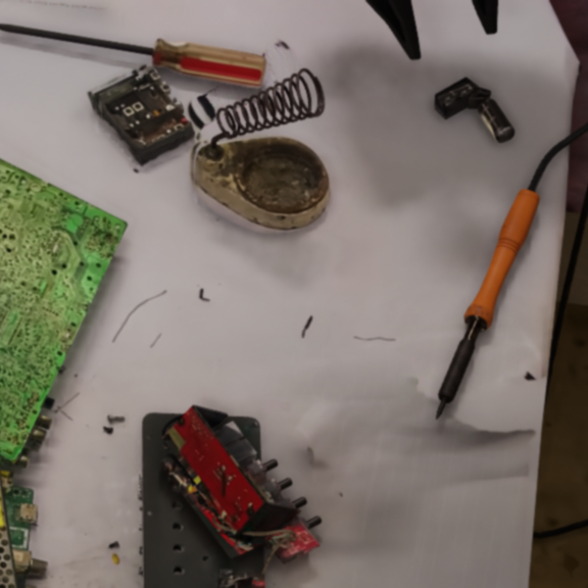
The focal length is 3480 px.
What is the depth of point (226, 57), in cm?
265.8
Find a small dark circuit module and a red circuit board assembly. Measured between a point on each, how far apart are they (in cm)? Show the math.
Small dark circuit module: at (149, 109), depth ≈ 263.2 cm
Red circuit board assembly: at (242, 487), depth ≈ 239.0 cm
Difference across the image ≈ 27.9 cm
Depth difference = 263.2 - 239.0 = 24.2 cm
Total distance = sqrt(difference across the image^2 + depth difference^2) = sqrt(27.9^2 + 24.2^2) = 36.9 cm
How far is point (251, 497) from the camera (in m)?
2.385
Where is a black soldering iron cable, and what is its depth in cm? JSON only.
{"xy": [567, 290], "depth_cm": 282.9}
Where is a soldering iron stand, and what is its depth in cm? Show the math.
Pixel: (289, 197)
Edge pixels: (196, 156), (311, 149)
Apparent span = sqrt((311 - 196)^2 + (156 - 149)^2) = 115 px
Physical span ≈ 8.7 cm
Distance = focal length * physical span / apparent span = 3480 * 8.7 / 115 = 263.3 cm
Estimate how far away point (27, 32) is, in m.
2.686
